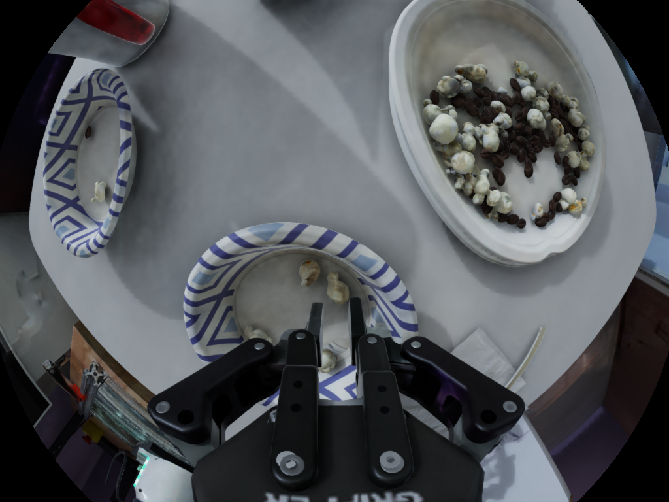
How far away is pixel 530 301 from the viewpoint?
0.170 m

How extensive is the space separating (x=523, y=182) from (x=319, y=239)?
0.157m

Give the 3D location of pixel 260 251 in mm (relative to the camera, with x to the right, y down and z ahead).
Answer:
(-43, 1, 134)

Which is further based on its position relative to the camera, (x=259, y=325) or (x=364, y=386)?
(x=259, y=325)

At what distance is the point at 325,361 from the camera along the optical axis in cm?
16.3

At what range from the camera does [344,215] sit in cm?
14.7

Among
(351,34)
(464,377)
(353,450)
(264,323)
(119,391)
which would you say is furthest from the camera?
(119,391)

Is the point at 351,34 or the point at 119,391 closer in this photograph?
the point at 351,34

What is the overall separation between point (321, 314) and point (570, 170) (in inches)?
9.03

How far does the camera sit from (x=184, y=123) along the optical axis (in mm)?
126

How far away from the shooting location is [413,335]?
0.128m

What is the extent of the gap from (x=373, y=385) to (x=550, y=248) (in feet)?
0.563

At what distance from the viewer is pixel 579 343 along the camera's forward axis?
198 millimetres

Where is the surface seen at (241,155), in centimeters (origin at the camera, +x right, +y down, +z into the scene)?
(-5.8, -6.0, 13.5)

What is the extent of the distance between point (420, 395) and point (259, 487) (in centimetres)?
7.8

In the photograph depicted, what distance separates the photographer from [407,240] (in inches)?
5.99

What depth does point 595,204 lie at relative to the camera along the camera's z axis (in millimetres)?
118
